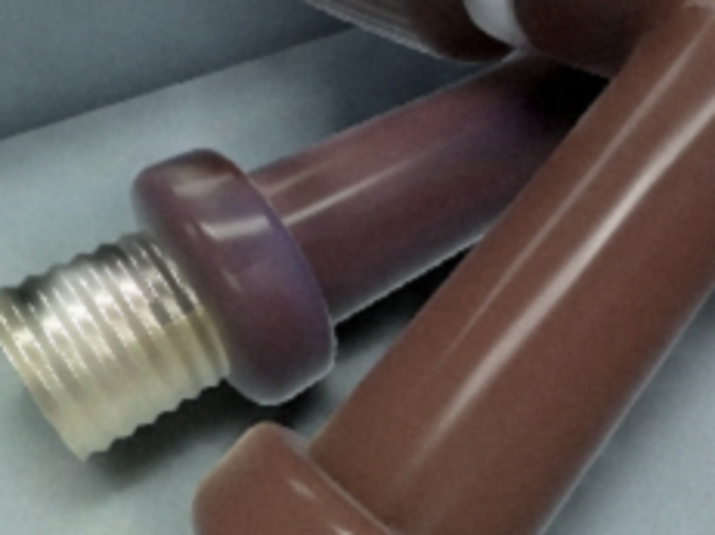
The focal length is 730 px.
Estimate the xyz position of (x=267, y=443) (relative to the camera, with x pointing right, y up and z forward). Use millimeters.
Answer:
(-5, -11, 47)

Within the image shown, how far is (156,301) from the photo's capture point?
0.064m

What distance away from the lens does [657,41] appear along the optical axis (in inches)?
2.16

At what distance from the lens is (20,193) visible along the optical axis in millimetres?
96

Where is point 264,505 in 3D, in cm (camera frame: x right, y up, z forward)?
(-0.4, -1.3, 4.4)

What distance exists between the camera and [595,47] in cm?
6.5

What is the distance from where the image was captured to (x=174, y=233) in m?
0.063

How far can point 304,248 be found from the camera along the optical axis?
6.7 centimetres

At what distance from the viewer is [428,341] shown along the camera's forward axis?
4.9cm

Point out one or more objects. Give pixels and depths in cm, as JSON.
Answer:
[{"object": "maroon faucet", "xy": [261, 295], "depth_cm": 6.2}]

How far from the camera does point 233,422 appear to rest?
0.246 feet

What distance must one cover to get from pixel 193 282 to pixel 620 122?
36mm
